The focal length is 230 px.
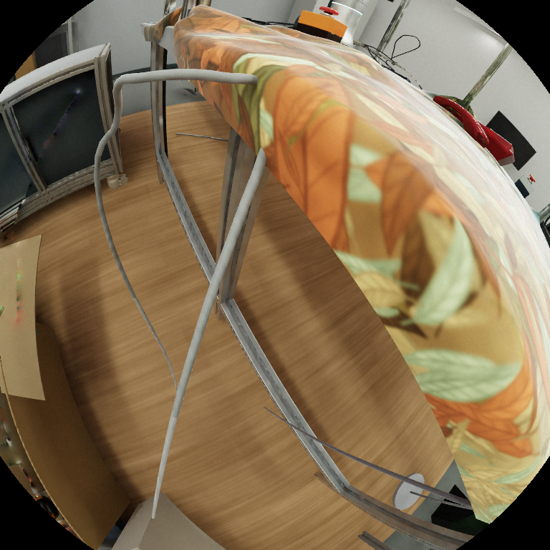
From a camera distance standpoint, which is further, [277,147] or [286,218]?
[286,218]

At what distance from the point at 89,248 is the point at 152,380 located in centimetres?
59.0

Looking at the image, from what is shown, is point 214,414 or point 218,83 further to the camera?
point 214,414

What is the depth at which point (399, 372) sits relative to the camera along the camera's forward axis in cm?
83.2

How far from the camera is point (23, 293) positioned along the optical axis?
31.5 cm

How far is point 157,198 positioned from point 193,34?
0.95 metres

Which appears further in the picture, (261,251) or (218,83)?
(261,251)

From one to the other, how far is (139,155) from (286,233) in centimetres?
94.5

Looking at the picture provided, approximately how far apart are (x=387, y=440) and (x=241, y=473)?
596 millimetres

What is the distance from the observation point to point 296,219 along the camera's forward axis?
104.4 cm

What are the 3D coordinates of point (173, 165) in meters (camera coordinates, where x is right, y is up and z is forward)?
(-0.531, 0.572, 1.012)

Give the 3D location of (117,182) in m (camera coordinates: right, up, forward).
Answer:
(-0.751, 0.440, 0.840)

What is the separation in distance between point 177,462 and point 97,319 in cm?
56.0

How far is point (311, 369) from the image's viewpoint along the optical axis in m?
0.76

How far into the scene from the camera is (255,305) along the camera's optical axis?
0.81 metres

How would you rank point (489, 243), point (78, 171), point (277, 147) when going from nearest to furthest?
point (489, 243), point (277, 147), point (78, 171)

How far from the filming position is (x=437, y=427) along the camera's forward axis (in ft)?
2.44

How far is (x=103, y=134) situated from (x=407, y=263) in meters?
1.09

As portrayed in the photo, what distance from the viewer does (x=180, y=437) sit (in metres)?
0.54

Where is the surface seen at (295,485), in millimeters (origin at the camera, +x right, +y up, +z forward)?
(71, -730, 543)

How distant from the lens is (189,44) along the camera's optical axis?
0.09m

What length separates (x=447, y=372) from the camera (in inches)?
1.91

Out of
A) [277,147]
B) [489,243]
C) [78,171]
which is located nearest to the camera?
[489,243]
